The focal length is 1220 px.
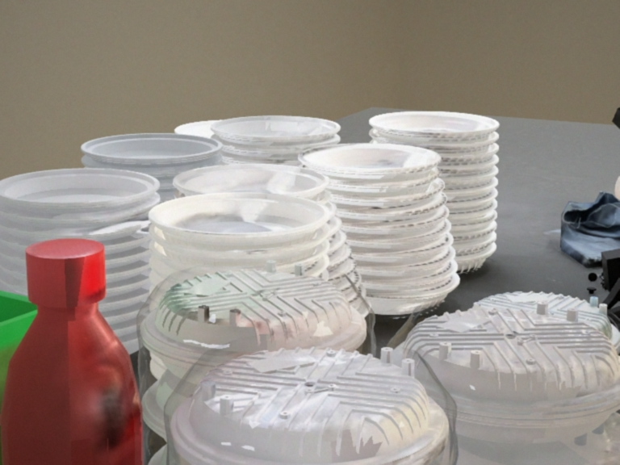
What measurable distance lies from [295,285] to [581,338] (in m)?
0.221

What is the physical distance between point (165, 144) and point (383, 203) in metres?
0.319

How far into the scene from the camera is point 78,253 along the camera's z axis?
0.716m

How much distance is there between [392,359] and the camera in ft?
2.546

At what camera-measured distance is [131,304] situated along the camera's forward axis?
1.236 metres

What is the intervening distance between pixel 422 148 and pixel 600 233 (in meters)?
0.358

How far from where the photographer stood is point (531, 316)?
87.6 cm

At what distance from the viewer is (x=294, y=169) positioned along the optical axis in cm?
137.9

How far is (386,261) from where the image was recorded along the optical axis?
4.541 feet

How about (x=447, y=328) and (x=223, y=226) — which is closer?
(x=447, y=328)

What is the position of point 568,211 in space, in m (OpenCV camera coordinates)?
(0.360, -0.030, 1.698)

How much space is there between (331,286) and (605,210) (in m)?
0.885

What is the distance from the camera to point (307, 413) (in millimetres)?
694

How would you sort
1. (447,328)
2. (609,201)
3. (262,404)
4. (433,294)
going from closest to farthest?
(262,404)
(447,328)
(433,294)
(609,201)

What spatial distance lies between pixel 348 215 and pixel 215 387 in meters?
0.686

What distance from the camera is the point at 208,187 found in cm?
136.4

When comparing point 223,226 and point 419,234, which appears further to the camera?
point 419,234

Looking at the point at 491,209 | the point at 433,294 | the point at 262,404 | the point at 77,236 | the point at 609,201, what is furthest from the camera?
the point at 609,201

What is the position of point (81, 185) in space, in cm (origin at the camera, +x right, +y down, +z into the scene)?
(-24.7, -5.1, 132.0)

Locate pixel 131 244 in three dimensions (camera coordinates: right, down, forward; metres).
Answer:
(-0.177, 0.012, 1.211)

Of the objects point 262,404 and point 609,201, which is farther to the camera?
point 609,201

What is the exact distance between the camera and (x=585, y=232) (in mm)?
1705

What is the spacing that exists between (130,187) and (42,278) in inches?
23.52
